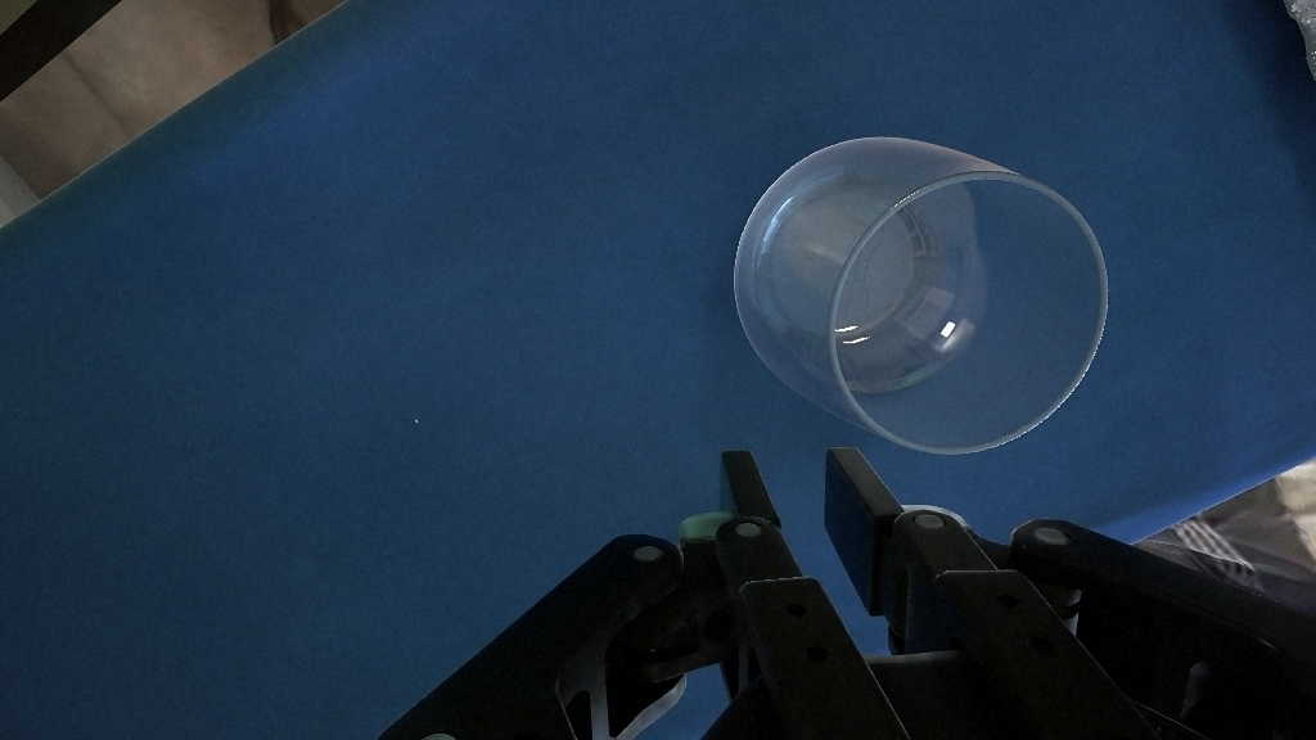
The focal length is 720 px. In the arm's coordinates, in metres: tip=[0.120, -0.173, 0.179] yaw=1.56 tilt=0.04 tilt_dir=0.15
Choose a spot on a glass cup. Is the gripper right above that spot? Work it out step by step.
Glass cup: pixel (925, 274)
Where the gripper would land: (727, 346)
Gap right in the picture ≈ 0.075 m
Gap up in the picture ≈ 0.028 m
Picture right, in the arm's axes = (cos(yaw), sin(yaw)) = (cos(1.56), sin(1.56)) = (0.011, 1.000)
Picture up, in the arm's axes = (-sin(yaw), cos(yaw)) = (-1.000, 0.011)
Move = gap right × picture right + gap up × picture up = 0.075 × (0.011, 1.000) + 0.028 × (-1.000, 0.011) = (-0.027, 0.075) m
Target = tip + move = (0.120, -0.173) + (-0.027, 0.075) = (0.093, -0.098) m
Length of the move = √((-0.027)² + 0.075²) = 0.080 m
Lined up (within 0.02 m)? 0.080 ≥ 0.02, so no
